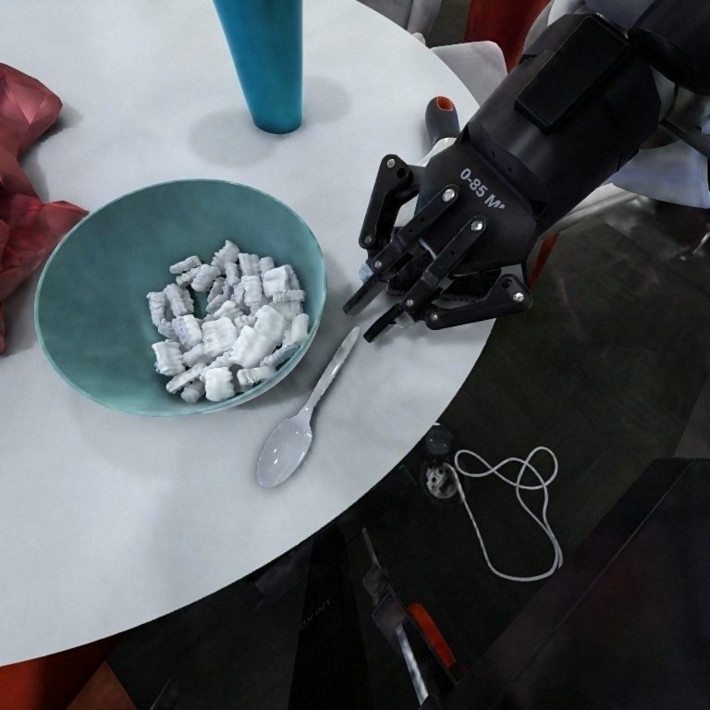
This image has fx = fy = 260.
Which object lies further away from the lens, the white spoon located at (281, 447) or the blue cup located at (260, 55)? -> The blue cup.
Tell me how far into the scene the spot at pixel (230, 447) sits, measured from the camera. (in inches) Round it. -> ~8 in.
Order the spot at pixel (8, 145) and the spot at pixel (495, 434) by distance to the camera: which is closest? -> The spot at pixel (8, 145).
